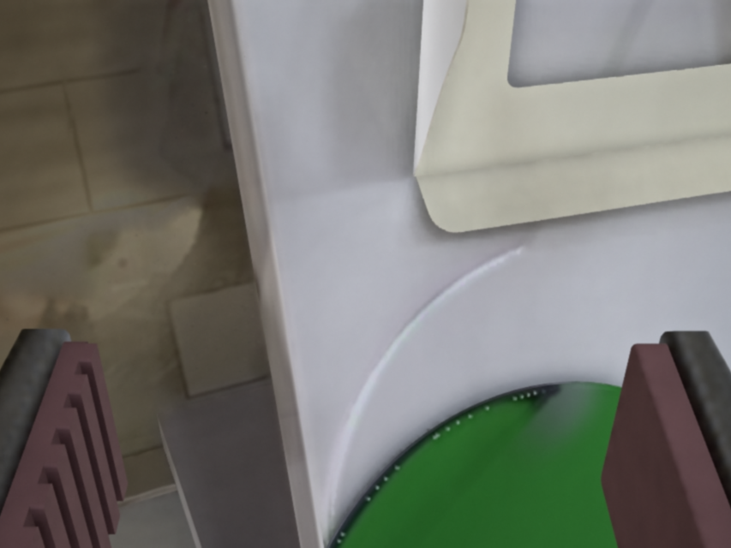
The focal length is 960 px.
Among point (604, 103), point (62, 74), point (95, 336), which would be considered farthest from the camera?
point (95, 336)

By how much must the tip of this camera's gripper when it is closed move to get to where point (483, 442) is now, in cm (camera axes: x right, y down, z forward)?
(3.5, 3.7, 18.7)

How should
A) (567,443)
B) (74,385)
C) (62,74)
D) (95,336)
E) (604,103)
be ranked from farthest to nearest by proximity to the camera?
(95,336) > (62,74) > (567,443) > (604,103) > (74,385)

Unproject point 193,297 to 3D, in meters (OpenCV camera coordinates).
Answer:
(-0.205, 0.028, 1.136)

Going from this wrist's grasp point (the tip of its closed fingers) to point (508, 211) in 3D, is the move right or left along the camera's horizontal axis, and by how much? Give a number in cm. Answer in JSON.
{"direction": "right", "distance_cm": 3.9}

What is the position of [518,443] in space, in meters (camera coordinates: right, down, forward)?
(0.046, 0.050, 0.285)

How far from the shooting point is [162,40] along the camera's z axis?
3.457 ft

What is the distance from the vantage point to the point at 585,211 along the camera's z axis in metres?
0.264

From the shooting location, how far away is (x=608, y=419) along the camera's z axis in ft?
0.964

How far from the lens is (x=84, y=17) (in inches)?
40.22

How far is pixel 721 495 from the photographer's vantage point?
0.073m

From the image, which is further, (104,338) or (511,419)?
(104,338)

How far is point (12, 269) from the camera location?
1060 mm

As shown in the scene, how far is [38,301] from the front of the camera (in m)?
1.078

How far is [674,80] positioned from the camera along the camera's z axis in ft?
0.873

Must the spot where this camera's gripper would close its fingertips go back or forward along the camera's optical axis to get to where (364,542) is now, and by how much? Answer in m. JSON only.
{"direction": "forward", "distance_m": 0.182}

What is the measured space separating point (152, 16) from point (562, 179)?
868mm

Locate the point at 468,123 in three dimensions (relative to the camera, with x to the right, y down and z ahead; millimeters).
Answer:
(27, -40, 253)

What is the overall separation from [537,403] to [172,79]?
866mm

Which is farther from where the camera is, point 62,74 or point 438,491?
point 62,74

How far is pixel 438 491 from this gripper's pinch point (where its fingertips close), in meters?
0.194

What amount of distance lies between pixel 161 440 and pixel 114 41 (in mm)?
475

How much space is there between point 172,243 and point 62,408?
1.053 m

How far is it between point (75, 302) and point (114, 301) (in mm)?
43

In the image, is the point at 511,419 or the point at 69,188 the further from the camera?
the point at 69,188

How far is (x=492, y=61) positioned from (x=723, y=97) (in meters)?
0.077

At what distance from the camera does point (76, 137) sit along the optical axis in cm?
104.9
